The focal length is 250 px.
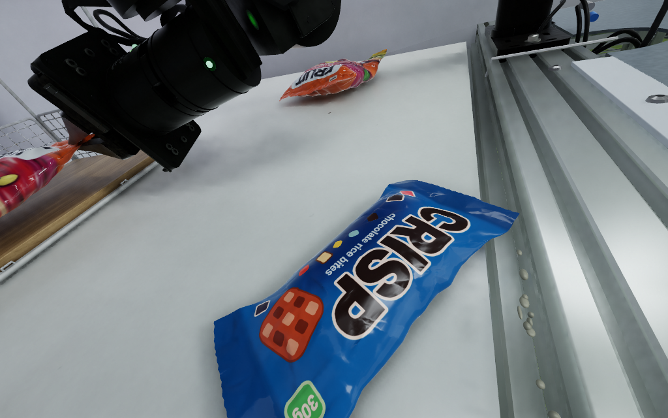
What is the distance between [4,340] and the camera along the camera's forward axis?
0.139m

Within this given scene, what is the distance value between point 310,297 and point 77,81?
0.730ft

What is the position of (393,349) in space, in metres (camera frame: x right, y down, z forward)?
(0.019, 0.045, 0.079)

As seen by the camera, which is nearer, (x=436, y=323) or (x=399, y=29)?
(x=436, y=323)

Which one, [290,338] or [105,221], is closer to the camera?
[290,338]

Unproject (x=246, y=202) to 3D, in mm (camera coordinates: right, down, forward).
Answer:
(-69, -5, 196)

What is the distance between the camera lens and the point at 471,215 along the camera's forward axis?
0.114m

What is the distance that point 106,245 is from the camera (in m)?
0.193

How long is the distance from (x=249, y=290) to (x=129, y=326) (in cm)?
6.4

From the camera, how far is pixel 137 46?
0.566ft

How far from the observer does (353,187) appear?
0.179m

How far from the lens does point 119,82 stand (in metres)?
0.175

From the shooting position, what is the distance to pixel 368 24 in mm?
579

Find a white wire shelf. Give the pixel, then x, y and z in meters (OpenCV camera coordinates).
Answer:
(64, 231), at (-0.240, 0.020, 0.218)

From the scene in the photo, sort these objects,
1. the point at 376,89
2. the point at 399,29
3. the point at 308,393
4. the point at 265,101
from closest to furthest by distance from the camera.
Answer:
the point at 308,393 → the point at 376,89 → the point at 265,101 → the point at 399,29

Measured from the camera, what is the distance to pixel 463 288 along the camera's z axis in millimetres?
104

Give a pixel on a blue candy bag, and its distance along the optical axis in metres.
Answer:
(360, 297), 0.086 metres

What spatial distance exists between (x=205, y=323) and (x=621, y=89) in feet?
0.989

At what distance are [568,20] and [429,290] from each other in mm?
511
